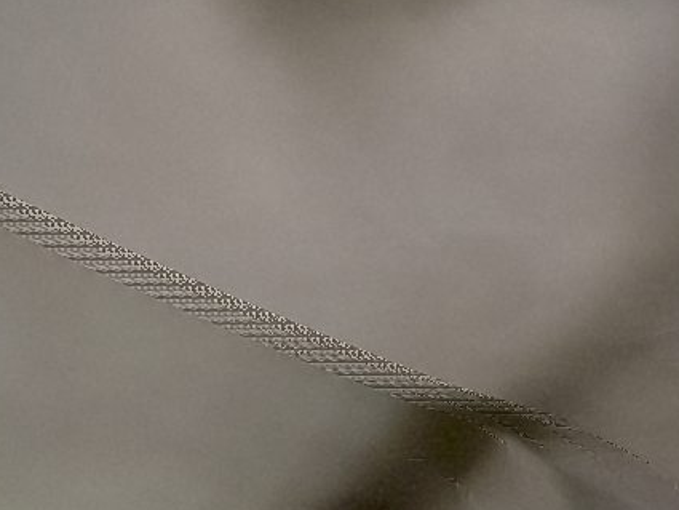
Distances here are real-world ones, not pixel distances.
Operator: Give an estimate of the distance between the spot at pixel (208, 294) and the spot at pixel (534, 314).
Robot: 1.2 centimetres
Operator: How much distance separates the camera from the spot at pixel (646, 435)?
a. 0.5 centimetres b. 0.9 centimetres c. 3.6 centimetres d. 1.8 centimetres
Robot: c.
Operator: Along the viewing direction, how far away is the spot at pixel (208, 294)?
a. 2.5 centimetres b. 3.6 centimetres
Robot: b.
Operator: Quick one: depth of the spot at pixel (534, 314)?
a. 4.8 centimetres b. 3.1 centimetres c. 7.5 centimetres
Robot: b.
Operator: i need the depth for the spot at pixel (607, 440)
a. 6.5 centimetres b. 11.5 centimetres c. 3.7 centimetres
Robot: c.
